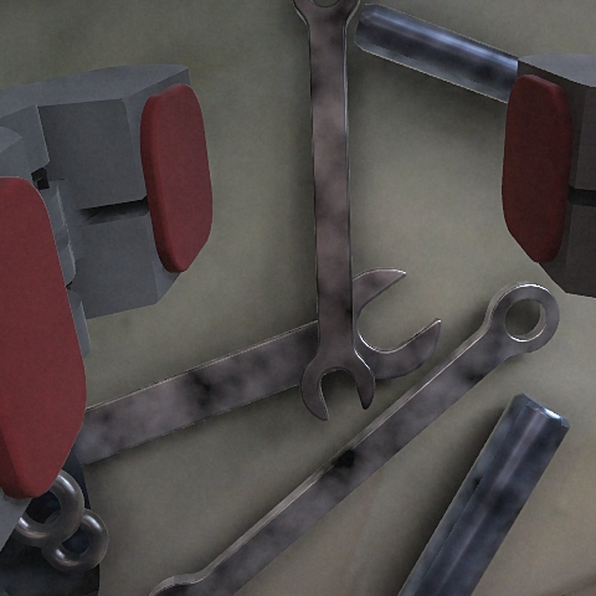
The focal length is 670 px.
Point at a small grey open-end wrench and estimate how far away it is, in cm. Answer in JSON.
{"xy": [335, 99], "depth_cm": 18.1}
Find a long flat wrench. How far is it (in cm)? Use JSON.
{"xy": [112, 415], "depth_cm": 19.2}
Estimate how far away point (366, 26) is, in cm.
17.0
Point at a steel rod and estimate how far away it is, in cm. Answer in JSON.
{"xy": [381, 37], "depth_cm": 17.0}
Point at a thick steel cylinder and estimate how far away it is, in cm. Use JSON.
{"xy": [507, 448], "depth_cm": 18.2}
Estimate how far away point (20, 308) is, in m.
0.066
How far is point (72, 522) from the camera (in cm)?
18.1
